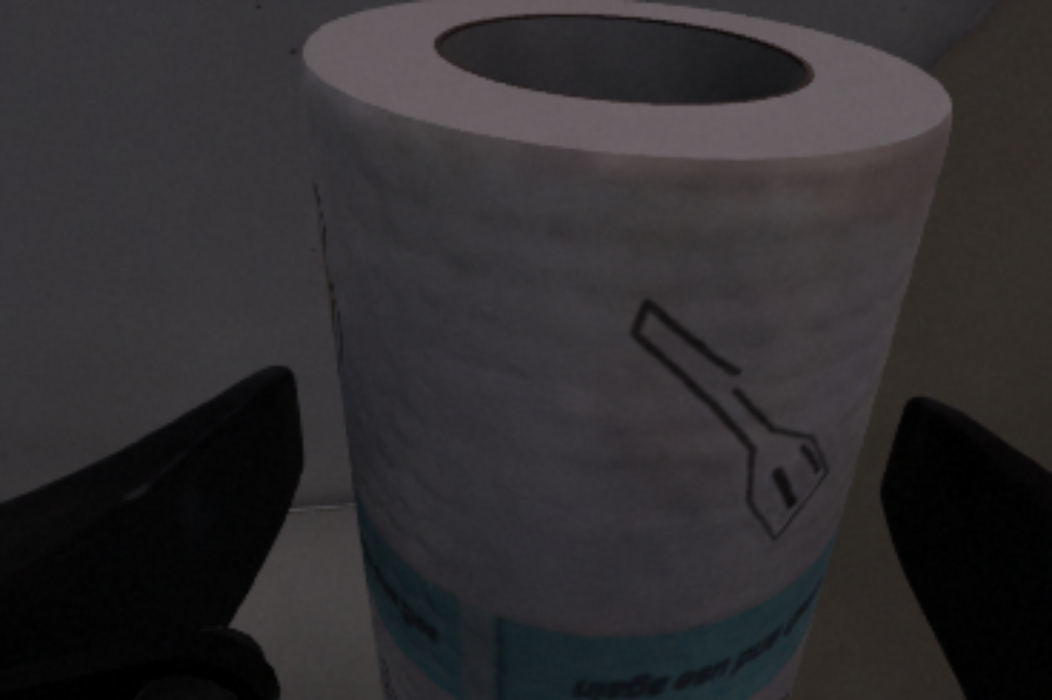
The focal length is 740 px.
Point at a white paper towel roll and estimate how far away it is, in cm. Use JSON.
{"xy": [573, 527], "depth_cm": 8.1}
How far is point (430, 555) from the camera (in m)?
0.09
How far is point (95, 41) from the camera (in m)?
0.34
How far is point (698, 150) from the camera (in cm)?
6.4
